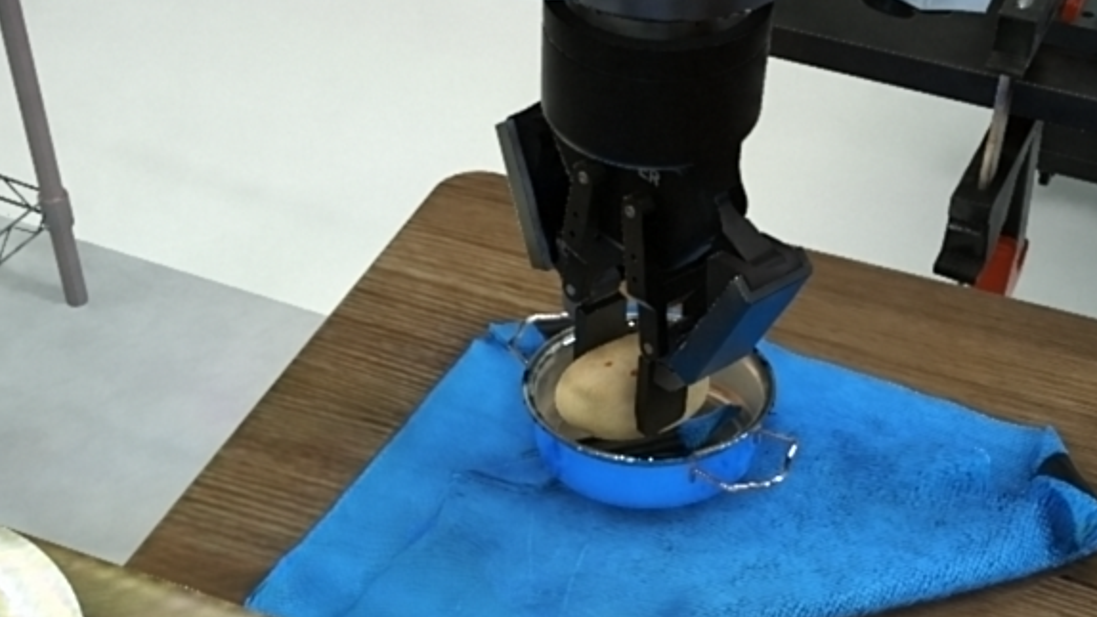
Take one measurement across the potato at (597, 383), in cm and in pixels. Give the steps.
Real span: about 3.4 cm
Endpoints: (596, 347), (600, 437)
Span in the image = sqrt((600 - 596)^2 + (437 - 347)^2) = 90 px
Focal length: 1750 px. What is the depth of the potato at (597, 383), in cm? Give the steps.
Distance from the camera = focal length * real span / span in the image = 1750 * 3.4 / 90 = 66.1 cm
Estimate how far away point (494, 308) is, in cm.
77.7
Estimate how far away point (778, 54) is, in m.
0.836
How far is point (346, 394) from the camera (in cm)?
73.6
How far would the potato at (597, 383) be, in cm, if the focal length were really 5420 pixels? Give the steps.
Distance from the camera = focal length * real span / span in the image = 5420 * 3.4 / 90 = 204.8 cm
